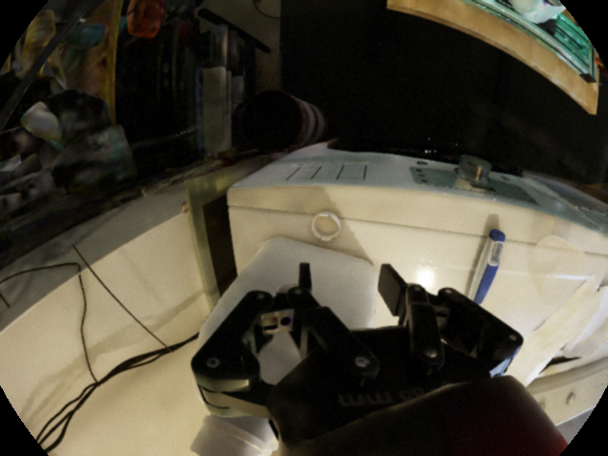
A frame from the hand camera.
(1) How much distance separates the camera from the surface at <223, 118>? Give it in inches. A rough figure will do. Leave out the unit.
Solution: 28
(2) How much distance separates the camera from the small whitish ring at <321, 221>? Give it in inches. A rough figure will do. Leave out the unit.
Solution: 11
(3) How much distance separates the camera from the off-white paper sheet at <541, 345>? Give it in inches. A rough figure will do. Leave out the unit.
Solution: 10
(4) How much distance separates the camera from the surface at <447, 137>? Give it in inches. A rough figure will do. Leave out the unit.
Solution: 40
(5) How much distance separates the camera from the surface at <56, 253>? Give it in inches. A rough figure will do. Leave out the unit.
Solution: 8
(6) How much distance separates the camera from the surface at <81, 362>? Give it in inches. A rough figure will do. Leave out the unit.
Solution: 7
